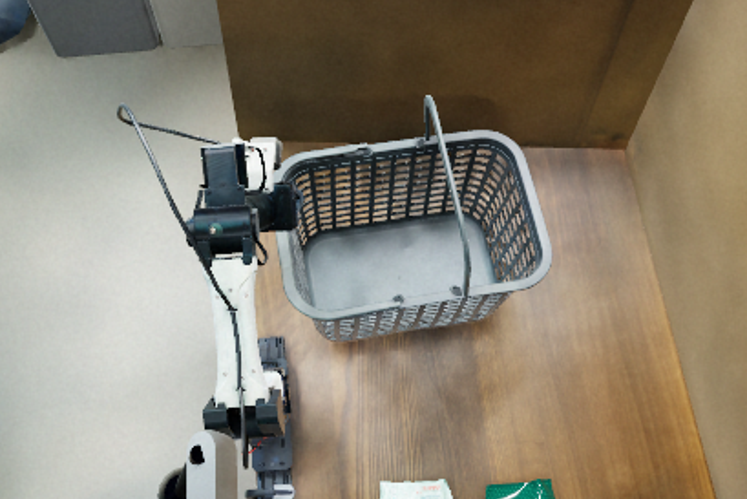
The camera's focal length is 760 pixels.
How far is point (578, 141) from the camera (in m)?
1.589
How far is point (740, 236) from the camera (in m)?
1.163
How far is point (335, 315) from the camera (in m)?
1.177
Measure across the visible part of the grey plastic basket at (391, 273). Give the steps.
Real size: about 44.0 cm
Edges: (279, 260), (533, 184)
Apparent size = sqrt((533 - 279)^2 + (260 - 184)^2) = 265 px
